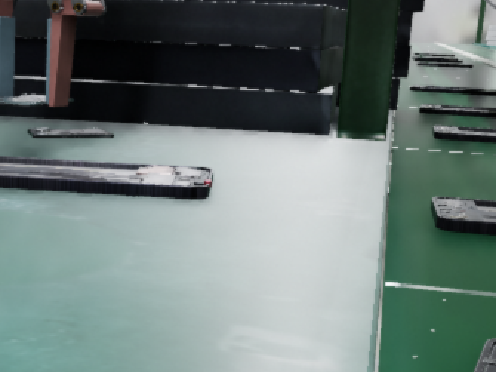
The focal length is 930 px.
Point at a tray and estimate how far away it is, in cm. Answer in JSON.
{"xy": [128, 107], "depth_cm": 88.2}
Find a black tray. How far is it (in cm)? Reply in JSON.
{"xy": [302, 21], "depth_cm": 82.5}
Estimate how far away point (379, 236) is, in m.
0.446
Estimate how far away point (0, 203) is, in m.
0.491
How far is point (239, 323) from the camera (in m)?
0.309
